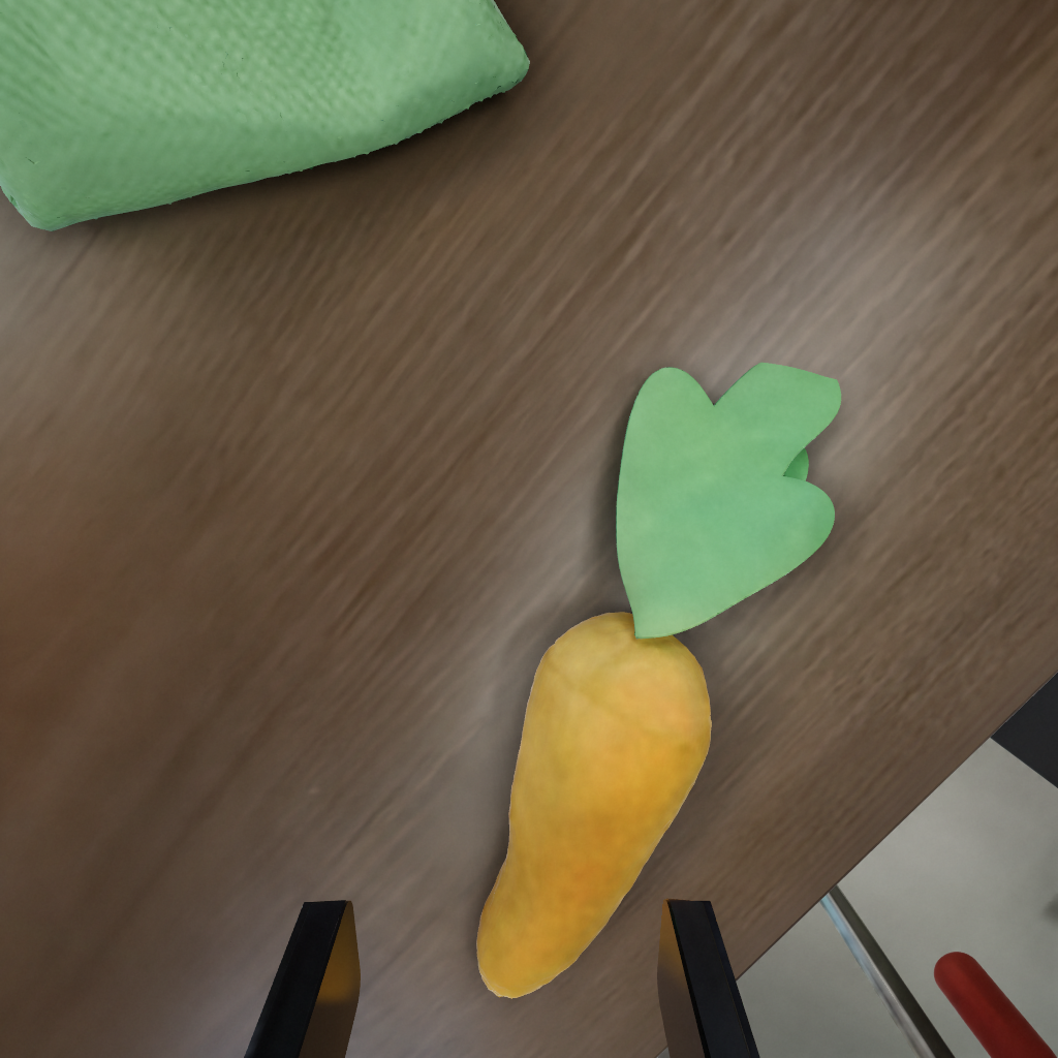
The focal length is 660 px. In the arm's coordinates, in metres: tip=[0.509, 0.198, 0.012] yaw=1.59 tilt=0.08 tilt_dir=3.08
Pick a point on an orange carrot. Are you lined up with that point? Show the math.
Orange carrot: at (684, 566)
Spot straight below the gripper: (513, 798)
Gap right in the picture: about 0.035 m
Gap up in the picture: about 0.056 m
Picture right, in the arm's axes = (cos(yaw), sin(yaw)) = (cos(1.59), sin(1.59)) = (-0.019, 1.000)
Picture up, in the arm's axes = (-sin(yaw), cos(yaw)) = (-1.000, -0.019)
Move = gap right * picture right + gap up * picture up = 0.035 * (-0.019, 1.000) + 0.056 * (-1.000, -0.019) = (-0.057, 0.034) m
Goal = tip + move = (0.509, 0.198) + (-0.057, 0.034) = (0.452, 0.232) m
Length of the move = sqrt((-0.057)^2 + 0.034^2) = 0.066 m
Lined up (within 0.02 m)? 0.066 >= 0.02, so no
